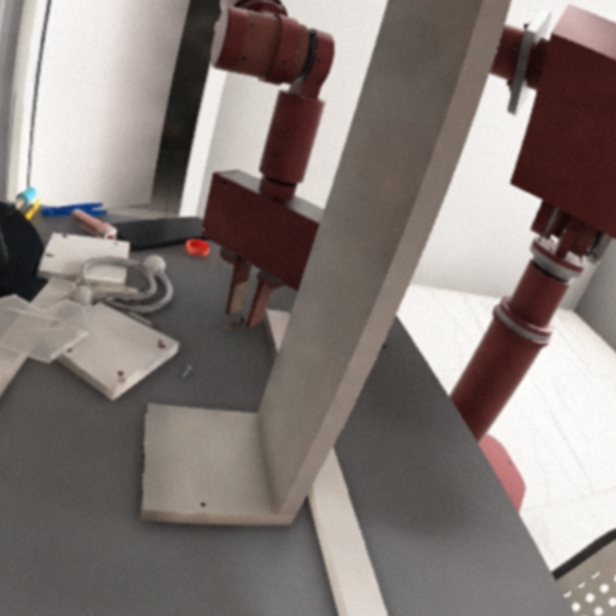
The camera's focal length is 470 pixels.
<question>Is the spot at (503,366) located more distant from the camera compared to the off-white c-shaped stand seen at (339,341)? Reply YES or NO.</question>
<answer>YES.</answer>
<question>Is the white panel seen at (109,368) located more distant from the camera compared to the spot at (476,410)? Reply YES or NO.</question>
<answer>NO.</answer>
<question>Is the spot at (428,570) located more distant from the camera compared to the spot at (505,500)? Reply YES or NO.</question>
<answer>NO.</answer>
